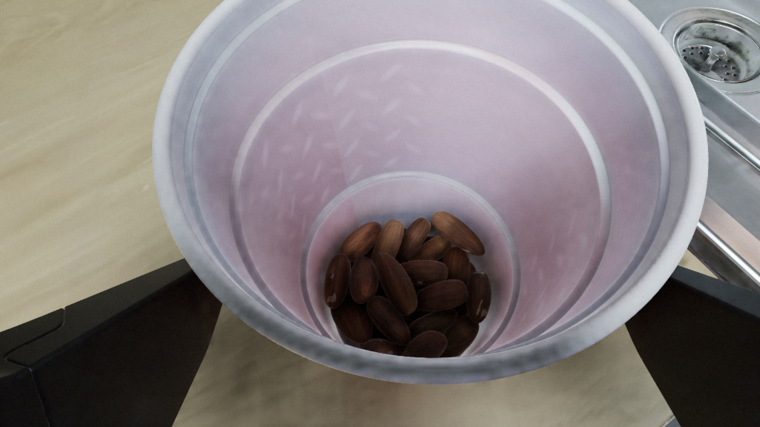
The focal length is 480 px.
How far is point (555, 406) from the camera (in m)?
0.18
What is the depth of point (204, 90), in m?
0.10
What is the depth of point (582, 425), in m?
0.17
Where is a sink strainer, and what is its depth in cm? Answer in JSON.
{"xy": [724, 47], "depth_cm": 49.9}
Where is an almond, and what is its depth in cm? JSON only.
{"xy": [386, 267], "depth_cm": 16.9}
